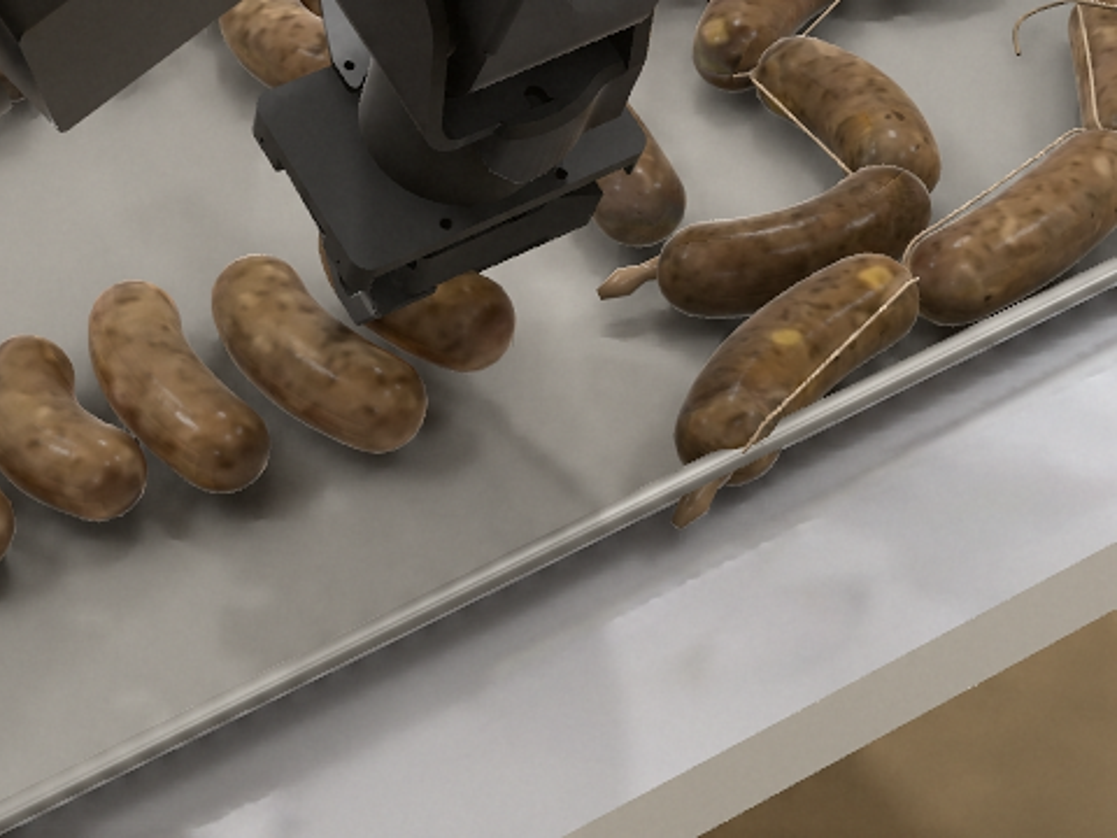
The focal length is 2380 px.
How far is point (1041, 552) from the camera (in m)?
0.700
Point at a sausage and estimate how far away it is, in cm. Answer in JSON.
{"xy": [77, 457], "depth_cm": 73.5}
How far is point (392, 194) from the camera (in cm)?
68.5
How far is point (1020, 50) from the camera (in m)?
0.900
